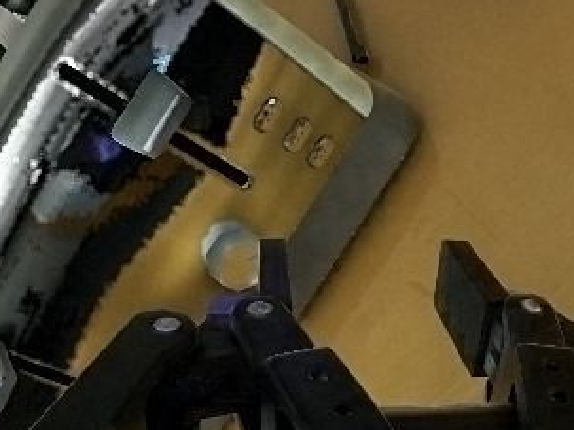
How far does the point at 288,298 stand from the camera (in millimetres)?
134

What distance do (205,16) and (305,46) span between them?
0.165ft

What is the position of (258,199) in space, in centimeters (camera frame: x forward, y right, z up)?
(27.9, -1.3, 0.7)

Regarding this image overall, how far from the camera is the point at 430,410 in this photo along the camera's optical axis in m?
0.098

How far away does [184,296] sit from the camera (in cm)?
27.8

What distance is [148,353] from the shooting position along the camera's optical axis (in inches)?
4.19

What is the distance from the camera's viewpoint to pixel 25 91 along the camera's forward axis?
22.9cm

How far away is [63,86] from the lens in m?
0.227

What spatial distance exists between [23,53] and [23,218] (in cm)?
6.9

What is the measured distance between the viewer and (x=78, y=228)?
0.243m

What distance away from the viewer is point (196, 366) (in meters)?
0.115

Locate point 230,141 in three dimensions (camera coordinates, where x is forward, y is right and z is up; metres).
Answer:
(0.262, -0.024, 0.032)

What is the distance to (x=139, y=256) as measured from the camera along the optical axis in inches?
10.24

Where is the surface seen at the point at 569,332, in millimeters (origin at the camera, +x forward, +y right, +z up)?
(127, 64, -26)
